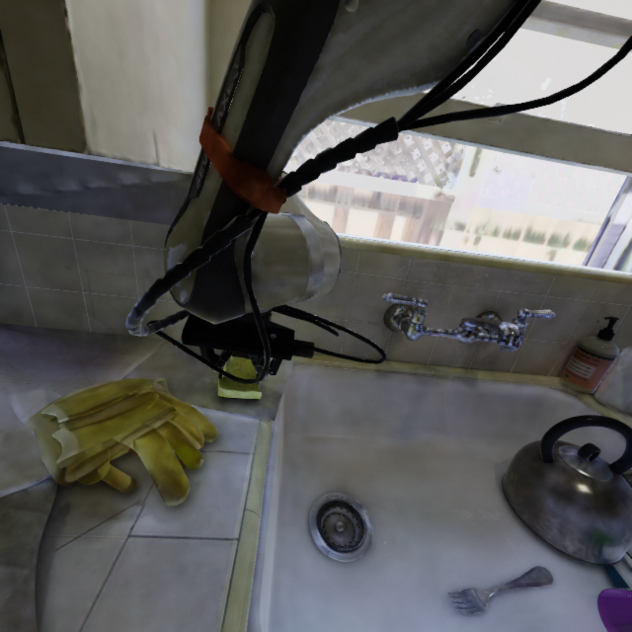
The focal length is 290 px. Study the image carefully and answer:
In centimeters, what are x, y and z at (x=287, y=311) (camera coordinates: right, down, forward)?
(-3.6, -0.6, 36.7)

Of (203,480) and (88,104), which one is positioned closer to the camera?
(88,104)

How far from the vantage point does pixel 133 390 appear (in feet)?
1.287

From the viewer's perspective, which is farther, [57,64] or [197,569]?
[197,569]

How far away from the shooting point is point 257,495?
35.2 centimetres

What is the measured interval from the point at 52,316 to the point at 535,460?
1.022 m

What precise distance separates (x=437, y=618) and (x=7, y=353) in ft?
2.736

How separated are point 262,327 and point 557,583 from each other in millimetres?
644

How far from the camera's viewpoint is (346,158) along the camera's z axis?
191mm

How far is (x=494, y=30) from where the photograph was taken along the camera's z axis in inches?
6.24

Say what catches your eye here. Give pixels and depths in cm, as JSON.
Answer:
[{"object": "kettle lid", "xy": [589, 451], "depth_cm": 50.4}, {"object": "yellow rubber gloves", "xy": [136, 417], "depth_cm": 37.0}, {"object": "soap bottle", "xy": [592, 366], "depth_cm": 65.3}, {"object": "steel kettle", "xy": [532, 488], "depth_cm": 52.7}, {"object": "faucet spout", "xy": [508, 337], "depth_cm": 40.8}, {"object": "fork", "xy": [530, 576], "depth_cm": 46.5}]

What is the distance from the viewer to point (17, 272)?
1.884 ft

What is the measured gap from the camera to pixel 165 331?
2.096 feet

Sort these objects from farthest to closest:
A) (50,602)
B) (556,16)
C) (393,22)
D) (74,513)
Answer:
(556,16) → (74,513) → (50,602) → (393,22)

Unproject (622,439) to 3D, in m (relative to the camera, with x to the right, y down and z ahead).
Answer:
(0.618, 0.250, 0.577)

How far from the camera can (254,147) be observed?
0.545 ft

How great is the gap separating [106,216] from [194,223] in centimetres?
46.3

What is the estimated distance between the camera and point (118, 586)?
25.6cm
